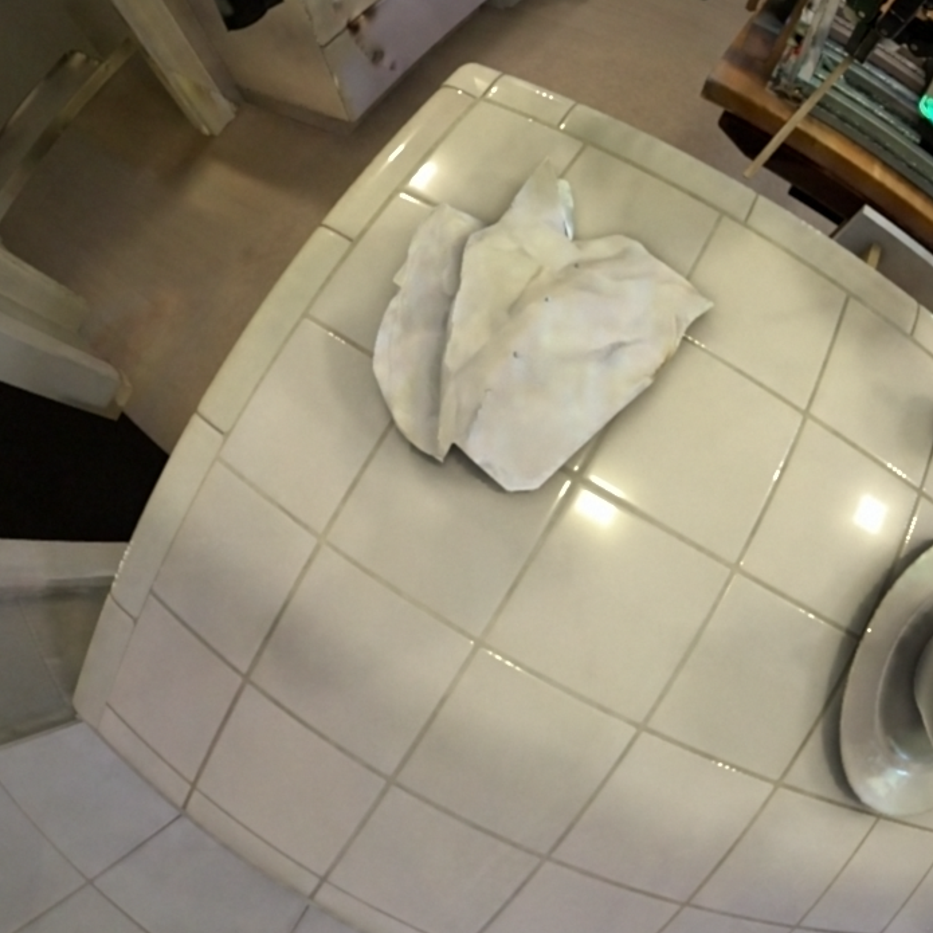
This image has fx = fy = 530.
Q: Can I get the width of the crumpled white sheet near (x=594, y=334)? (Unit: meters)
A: Looks like 0.15 meters.
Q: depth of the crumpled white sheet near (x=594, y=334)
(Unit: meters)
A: It's roughly 0.29 meters from the lens.
